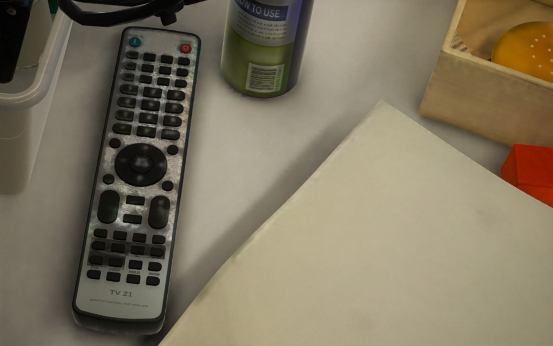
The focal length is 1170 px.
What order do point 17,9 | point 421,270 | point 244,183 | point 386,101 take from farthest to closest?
point 386,101
point 244,183
point 421,270
point 17,9

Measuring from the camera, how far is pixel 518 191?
65.5 centimetres

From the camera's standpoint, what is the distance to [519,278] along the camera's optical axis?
2.037ft

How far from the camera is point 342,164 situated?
2.146 ft

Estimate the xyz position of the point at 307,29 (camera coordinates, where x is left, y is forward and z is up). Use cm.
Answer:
(-1.8, 69.6, 8.5)

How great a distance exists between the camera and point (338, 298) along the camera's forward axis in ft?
1.98

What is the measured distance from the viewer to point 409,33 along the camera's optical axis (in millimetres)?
774

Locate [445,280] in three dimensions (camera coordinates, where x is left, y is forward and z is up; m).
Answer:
(-0.089, 0.615, -0.056)

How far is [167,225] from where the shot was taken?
0.64m

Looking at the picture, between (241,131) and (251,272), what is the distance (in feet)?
0.42

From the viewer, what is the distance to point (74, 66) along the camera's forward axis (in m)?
0.72

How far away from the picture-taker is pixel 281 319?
0.59 meters

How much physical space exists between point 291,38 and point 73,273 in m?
0.19

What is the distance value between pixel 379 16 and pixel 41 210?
265 mm

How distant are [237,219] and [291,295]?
0.09 m

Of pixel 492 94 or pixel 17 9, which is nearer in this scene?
pixel 17 9

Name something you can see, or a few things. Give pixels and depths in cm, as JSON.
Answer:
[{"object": "remote control", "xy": [147, 128], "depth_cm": 67.6}]

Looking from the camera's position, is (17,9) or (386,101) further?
(386,101)
